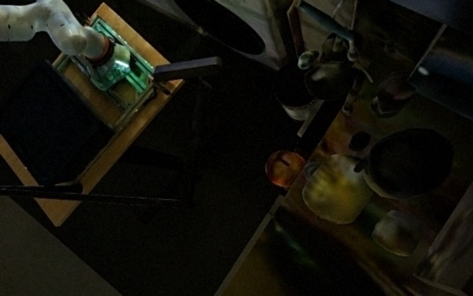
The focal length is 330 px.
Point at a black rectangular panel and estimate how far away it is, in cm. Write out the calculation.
Position in the image: (44, 146)
Endpoints: (11, 89), (87, 165)
Size in pixels = √((87 - 11)² + (165 - 89)²) = 107 px
Real size ≈ 47.2 cm
Distance = focal length · real size / size in pixels = 330 · 47.2 / 107 = 145.6 cm
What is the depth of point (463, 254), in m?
0.506
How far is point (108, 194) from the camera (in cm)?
241.7
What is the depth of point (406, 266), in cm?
103.2
